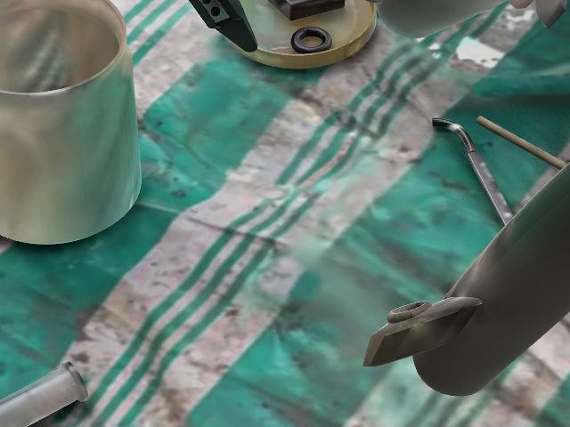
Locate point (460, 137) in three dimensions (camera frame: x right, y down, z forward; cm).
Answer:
(11.5, -5.0, 139.8)

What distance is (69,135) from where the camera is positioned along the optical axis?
49.73 inches

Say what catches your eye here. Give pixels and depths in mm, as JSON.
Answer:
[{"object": "black ring", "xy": [297, 36], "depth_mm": 1459}, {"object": "twig", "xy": [493, 127], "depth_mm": 1399}, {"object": "grey flanged cylinder", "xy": [58, 390], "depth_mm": 1219}]

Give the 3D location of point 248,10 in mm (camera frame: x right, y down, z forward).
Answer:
(-26, -143, 1489)

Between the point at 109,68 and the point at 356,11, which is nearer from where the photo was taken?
the point at 109,68

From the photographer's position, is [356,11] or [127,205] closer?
[127,205]

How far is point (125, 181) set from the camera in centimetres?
132.3

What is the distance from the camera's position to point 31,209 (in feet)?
4.27

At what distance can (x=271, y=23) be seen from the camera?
147.9 centimetres

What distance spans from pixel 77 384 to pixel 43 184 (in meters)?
0.14

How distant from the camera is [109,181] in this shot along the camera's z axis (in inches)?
51.49

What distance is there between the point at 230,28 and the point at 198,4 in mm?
28

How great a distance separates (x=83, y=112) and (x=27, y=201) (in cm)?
7.5

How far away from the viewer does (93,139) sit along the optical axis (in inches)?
50.19

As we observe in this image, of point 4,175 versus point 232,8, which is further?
point 4,175

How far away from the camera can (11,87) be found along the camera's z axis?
136.7 cm

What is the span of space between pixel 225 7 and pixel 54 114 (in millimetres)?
127

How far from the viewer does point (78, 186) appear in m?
1.29
